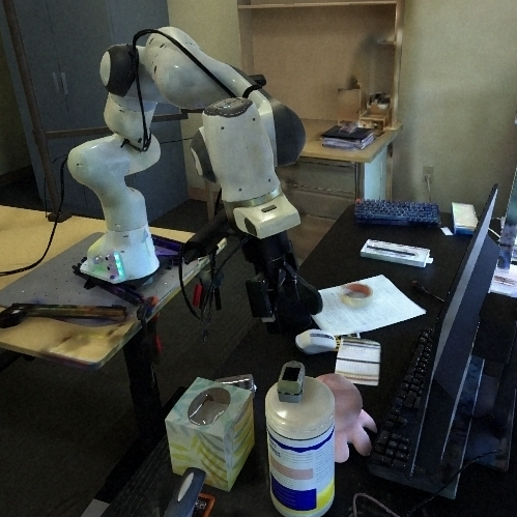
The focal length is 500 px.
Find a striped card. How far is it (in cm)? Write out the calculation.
Position in the image: (349, 363)
Edge pixels: (336, 357), (380, 364)
Apparent size = √((380 − 336)² + (364 − 357)²) = 45 px
True size ≈ 9.9 cm
Distance from the camera = focal length × true size / apparent size = 500 × 9.9 / 45 = 110.0 cm
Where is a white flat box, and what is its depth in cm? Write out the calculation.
Position in the image: (408, 259)
Edge pixels: (362, 247), (432, 259)
Apparent size = √((432 − 362)² + (259 − 247)²) = 71 px
True size ≈ 22.6 cm
Distance from the camera = focal length × true size / apparent size = 500 × 22.6 / 71 = 159.2 cm
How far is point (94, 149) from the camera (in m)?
1.232
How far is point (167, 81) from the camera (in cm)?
89.6
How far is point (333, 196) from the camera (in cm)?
275.9
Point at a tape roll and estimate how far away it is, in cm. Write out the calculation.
Position in the image: (357, 302)
Edge pixels: (340, 295), (372, 295)
Apparent size = 372 − 340 = 32 px
True size ≈ 8.7 cm
Distance from the camera = focal length × true size / apparent size = 500 × 8.7 / 32 = 135.9 cm
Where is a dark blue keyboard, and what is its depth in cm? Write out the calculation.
Position in the image: (403, 209)
Edge pixels: (354, 210), (440, 215)
Apparent size = √((440 − 354)² + (215 − 210)²) = 86 px
True size ≈ 31.7 cm
Distance from the camera = focal length × true size / apparent size = 500 × 31.7 / 86 = 184.3 cm
